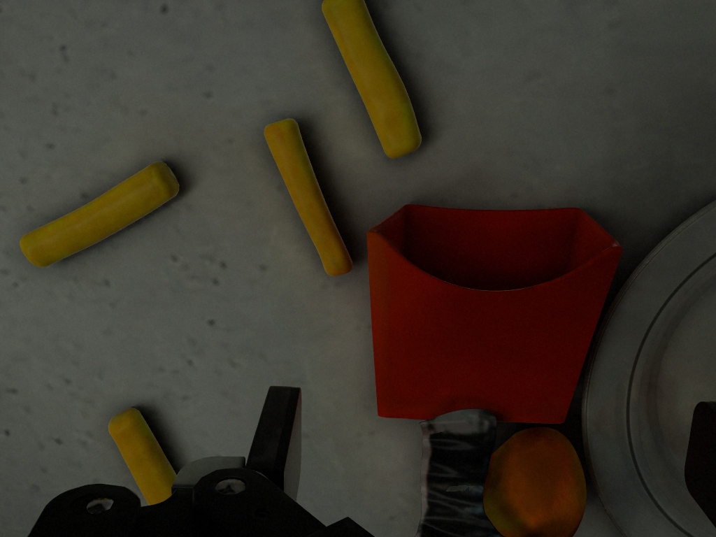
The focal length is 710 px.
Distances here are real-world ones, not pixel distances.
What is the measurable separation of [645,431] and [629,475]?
1.6 cm

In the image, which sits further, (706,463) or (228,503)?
(706,463)

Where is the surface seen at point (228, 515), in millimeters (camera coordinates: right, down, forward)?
(-19, 36, 102)

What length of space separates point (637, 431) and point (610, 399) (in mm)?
17

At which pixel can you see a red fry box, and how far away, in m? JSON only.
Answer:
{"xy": [526, 301], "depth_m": 0.206}

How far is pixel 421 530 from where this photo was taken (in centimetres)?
22.0

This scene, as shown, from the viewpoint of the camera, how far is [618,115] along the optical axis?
0.23 metres

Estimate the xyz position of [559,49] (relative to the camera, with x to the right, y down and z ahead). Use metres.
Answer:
(0.063, -0.069, 0.223)

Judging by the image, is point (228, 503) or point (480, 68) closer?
point (228, 503)

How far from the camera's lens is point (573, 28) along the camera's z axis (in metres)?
0.22

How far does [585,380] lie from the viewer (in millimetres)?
232

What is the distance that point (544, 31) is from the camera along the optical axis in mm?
221

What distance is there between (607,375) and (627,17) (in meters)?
0.11

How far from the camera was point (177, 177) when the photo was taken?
23.5 cm

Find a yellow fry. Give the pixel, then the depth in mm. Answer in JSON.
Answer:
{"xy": [57, 238], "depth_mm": 228}

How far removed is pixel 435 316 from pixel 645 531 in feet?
0.38

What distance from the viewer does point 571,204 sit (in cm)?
23.5

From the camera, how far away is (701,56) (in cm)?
22.3
